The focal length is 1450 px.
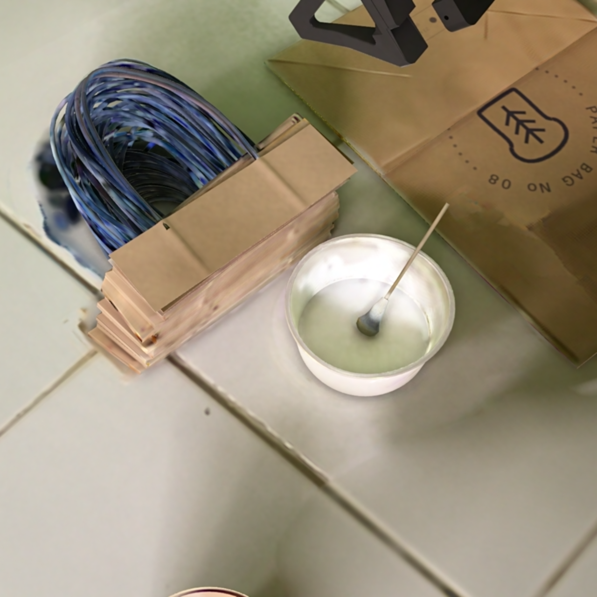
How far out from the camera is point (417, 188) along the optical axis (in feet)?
3.310

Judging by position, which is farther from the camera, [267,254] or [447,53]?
[447,53]

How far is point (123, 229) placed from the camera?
0.899 m

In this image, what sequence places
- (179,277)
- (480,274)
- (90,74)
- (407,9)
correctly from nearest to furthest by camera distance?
1. (407,9)
2. (179,277)
3. (90,74)
4. (480,274)

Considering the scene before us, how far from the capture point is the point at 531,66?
1.074 meters

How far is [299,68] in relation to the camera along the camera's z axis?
105.7cm

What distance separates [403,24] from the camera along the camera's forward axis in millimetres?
710

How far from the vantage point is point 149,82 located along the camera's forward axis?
0.934 metres

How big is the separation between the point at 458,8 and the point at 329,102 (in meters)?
0.351

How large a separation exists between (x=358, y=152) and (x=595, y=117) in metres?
0.181

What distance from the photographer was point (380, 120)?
103.6cm

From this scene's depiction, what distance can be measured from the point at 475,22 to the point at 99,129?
1.089ft

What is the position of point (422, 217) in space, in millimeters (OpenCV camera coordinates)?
(85, -56, 996)

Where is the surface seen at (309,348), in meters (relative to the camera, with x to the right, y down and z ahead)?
(0.007, 0.032, 0.926)

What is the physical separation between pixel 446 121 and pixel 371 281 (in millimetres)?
153

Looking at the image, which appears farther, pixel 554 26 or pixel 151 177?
pixel 554 26

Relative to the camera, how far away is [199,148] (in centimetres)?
94.7
